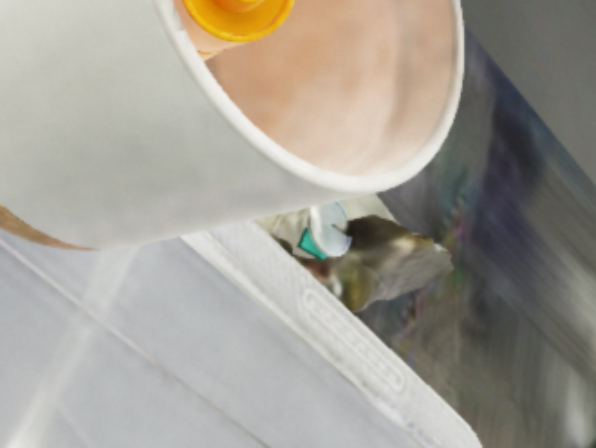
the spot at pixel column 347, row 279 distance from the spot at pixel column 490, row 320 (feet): 2
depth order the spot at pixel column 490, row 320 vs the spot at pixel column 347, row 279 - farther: spot at pixel column 490, row 320
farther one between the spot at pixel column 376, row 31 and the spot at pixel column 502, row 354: spot at pixel column 502, row 354
